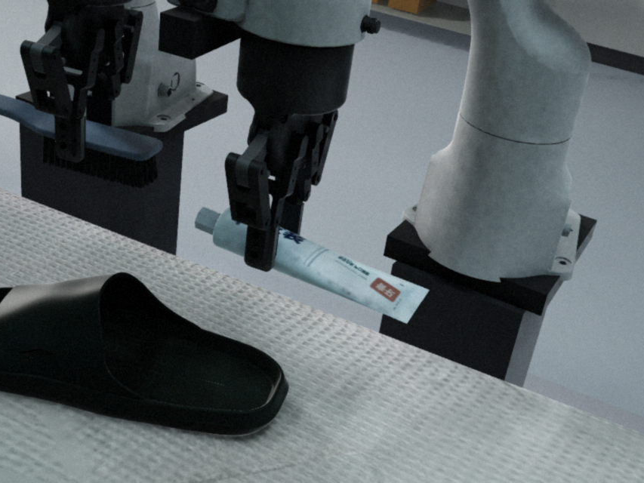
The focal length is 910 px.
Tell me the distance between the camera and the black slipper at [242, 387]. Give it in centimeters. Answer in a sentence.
I'd say 69.4 centimeters.
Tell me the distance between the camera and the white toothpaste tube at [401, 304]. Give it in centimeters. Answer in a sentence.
I'd say 64.4 centimeters.
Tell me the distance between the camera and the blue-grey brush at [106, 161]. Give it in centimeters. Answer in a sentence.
I'd say 71.4 centimeters.
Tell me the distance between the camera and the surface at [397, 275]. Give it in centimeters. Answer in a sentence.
I'd say 92.1 centimeters.
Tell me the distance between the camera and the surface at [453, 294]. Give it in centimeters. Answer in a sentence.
I'd say 89.8 centimeters.
